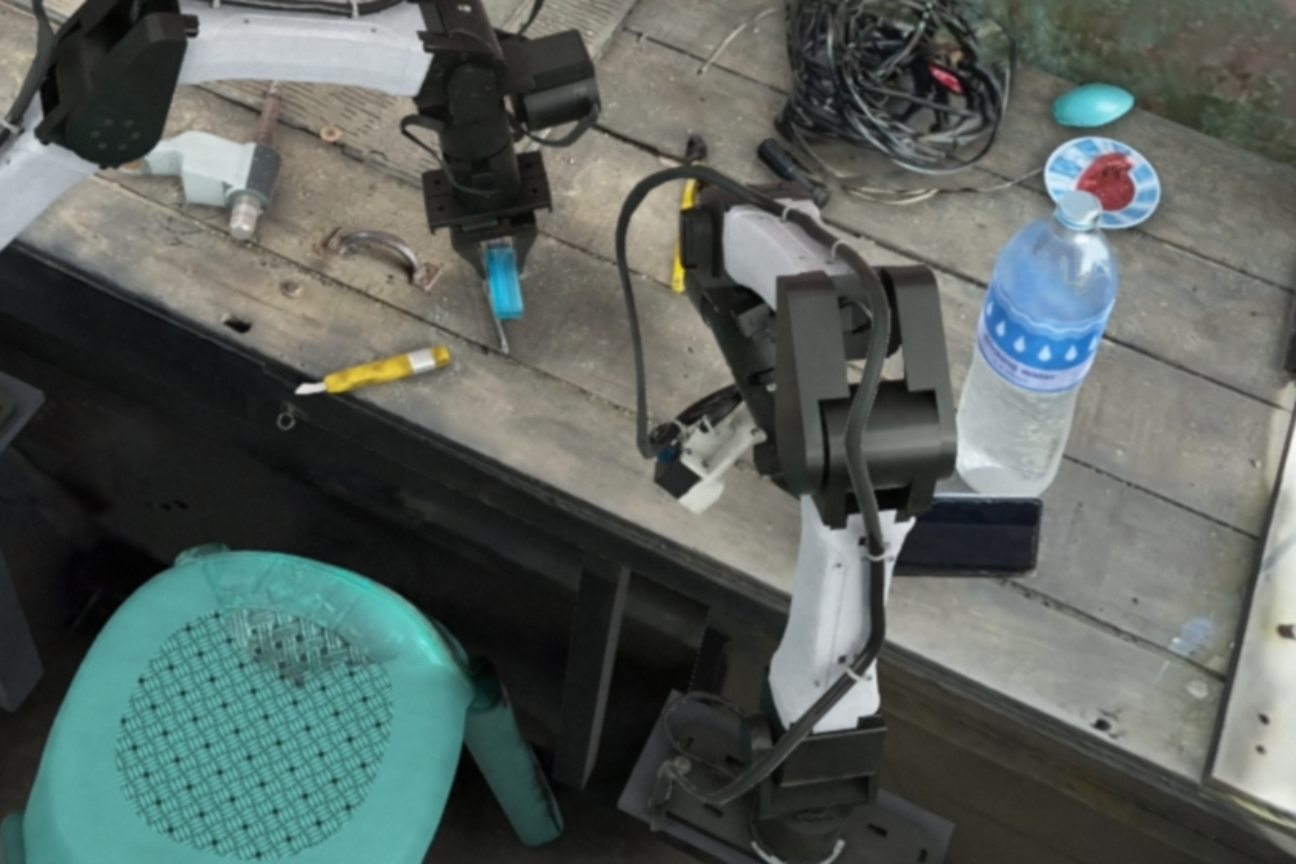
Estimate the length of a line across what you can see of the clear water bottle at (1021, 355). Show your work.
True size ≈ 8.3 cm
Endpoints: (976, 340), (1084, 376)
Apparent size = √((1084 − 976)² + (376 − 340)²) = 114 px
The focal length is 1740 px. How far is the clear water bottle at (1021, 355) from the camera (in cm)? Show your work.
Distance = focal length × true size ÷ apparent size = 1740 × 8.3 ÷ 114 = 126.7 cm
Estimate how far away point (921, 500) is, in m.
1.01
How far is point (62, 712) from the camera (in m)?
1.39
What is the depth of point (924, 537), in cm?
131.2
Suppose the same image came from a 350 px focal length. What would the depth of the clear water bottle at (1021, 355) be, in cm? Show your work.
Distance = focal length × true size ÷ apparent size = 350 × 8.3 ÷ 114 = 25.5 cm
